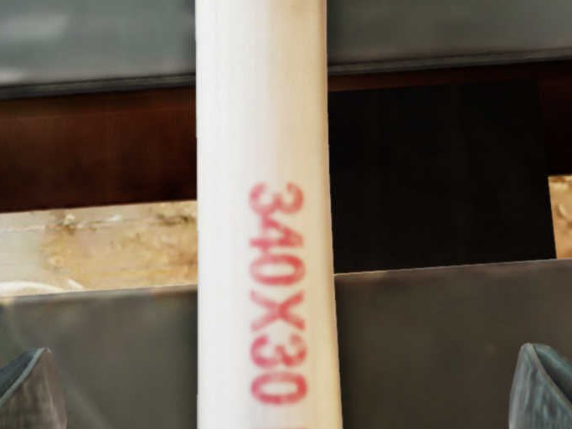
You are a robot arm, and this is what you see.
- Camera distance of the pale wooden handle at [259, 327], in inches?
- I'd estimate 5.9 in.
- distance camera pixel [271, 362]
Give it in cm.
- 15.0 cm from the camera.
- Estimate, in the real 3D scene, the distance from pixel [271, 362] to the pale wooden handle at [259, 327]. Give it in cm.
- Close to 0.8 cm.
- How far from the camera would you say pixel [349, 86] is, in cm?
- About 41.3 cm from the camera.
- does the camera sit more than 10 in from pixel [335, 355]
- No
